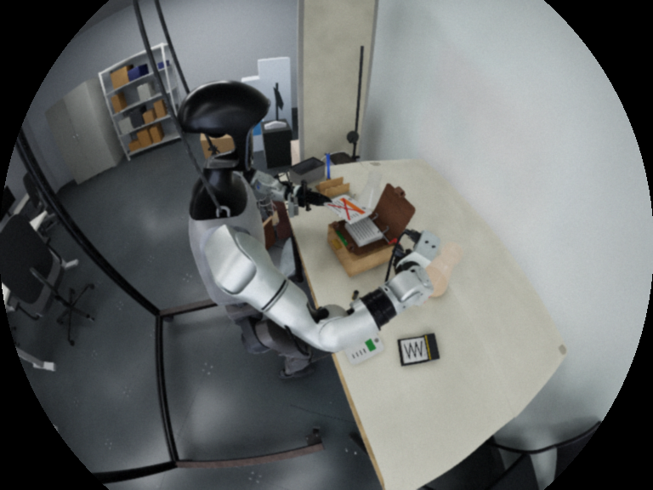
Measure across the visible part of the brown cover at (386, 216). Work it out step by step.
Physical size ≈ 19.8 cm
Endpoints: (347, 244), (408, 201)
Size in pixels = √((408 − 347)² + (244 − 201)²) = 75 px
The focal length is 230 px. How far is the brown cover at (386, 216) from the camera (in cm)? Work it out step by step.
Depth = focal length × physical size ÷ size in pixels = 230 × 19.8 ÷ 75 = 60.7 cm
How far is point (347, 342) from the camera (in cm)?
33.0
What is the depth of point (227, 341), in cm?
120.1
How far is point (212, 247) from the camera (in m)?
0.30
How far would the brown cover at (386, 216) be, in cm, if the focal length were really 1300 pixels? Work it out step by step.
Depth = focal length × physical size ÷ size in pixels = 1300 × 19.8 ÷ 75 = 343.2 cm
